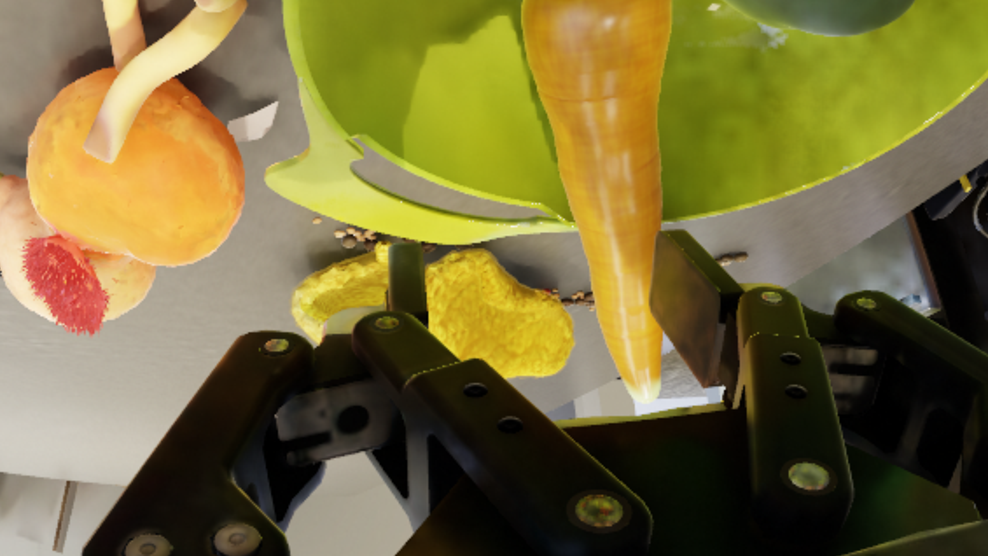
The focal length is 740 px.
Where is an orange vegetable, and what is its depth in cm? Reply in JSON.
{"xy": [576, 30], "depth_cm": 16.3}
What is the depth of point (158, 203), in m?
0.243
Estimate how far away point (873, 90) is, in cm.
19.8
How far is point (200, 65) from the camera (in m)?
0.286
